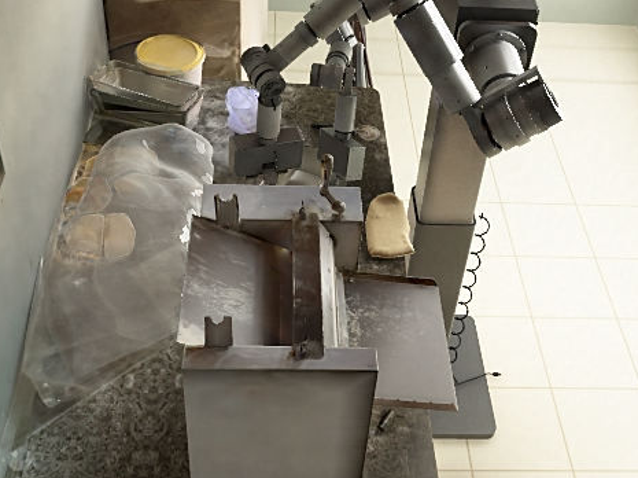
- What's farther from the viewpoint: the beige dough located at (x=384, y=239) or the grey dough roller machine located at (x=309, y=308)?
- the beige dough
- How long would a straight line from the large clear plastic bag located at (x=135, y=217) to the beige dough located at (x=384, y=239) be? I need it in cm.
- 60 cm
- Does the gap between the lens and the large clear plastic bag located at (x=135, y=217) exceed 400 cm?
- no
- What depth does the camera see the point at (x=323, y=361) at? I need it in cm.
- 141 cm
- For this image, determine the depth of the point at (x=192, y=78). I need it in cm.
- 251 cm
